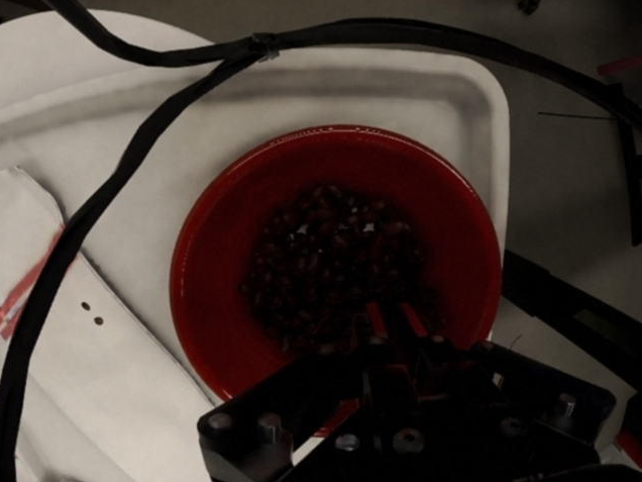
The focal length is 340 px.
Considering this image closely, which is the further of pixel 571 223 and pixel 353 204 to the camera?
pixel 571 223

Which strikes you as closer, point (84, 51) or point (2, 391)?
point (2, 391)

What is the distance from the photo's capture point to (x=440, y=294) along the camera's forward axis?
186 mm

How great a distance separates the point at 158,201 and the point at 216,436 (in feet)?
0.527

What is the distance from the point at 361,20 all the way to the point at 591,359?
1.649 metres

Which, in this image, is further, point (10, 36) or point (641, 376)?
point (641, 376)

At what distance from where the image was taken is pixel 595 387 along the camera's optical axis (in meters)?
0.079

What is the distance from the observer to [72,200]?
0.189 meters

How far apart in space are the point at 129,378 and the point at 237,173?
18.2 cm

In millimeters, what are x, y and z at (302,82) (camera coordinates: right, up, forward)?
(-10, 86, 172)

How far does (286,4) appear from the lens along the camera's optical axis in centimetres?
80.0

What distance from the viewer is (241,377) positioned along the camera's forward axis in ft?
0.561

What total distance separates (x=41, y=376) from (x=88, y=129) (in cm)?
20.9

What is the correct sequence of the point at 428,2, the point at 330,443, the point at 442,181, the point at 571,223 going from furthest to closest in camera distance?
the point at 571,223, the point at 428,2, the point at 442,181, the point at 330,443

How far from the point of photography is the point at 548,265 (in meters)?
0.999

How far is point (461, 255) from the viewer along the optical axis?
0.550ft

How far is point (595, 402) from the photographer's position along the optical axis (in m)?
0.072

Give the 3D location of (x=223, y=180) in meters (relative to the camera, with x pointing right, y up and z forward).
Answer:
(-0.040, 0.025, 0.135)

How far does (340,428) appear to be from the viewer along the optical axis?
7.7 centimetres

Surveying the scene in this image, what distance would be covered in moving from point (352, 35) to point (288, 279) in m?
0.127

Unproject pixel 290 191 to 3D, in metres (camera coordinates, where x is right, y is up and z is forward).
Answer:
(-0.016, 0.026, 0.175)

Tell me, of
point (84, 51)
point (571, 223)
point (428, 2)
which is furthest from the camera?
point (571, 223)

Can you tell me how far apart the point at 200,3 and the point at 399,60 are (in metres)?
0.947
